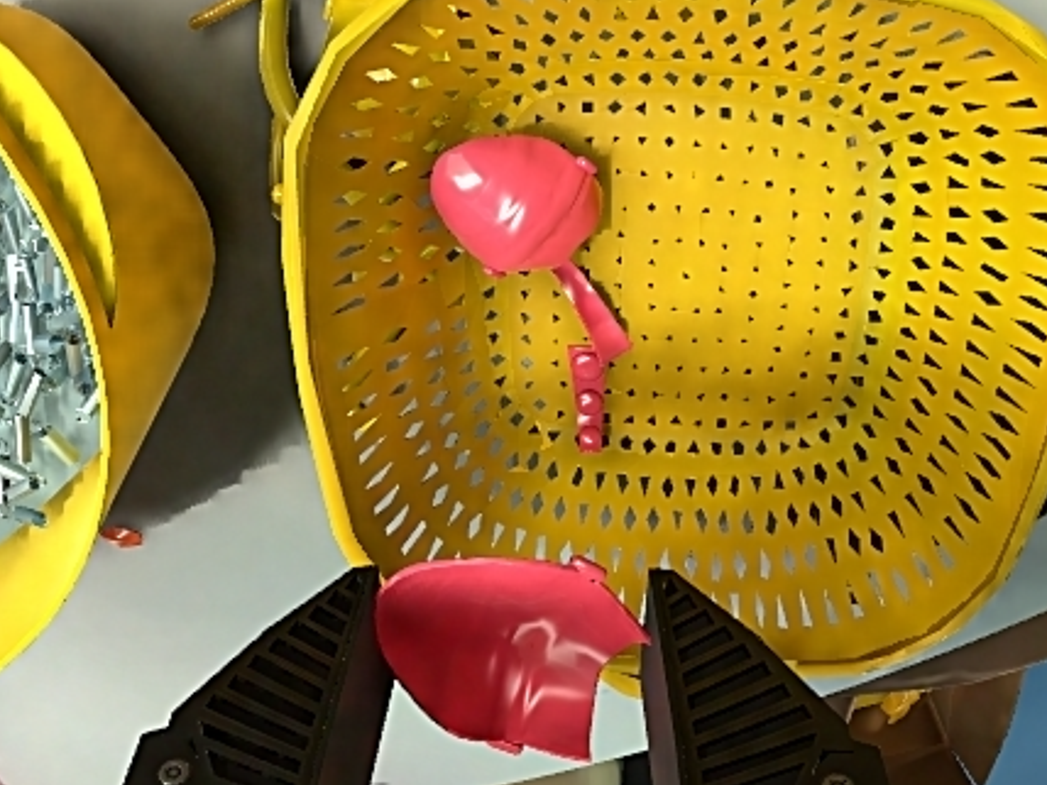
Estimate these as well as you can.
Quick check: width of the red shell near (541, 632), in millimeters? About 42mm.
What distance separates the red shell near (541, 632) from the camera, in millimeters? About 146mm.
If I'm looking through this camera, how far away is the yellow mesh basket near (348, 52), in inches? Maybe 5.2in.
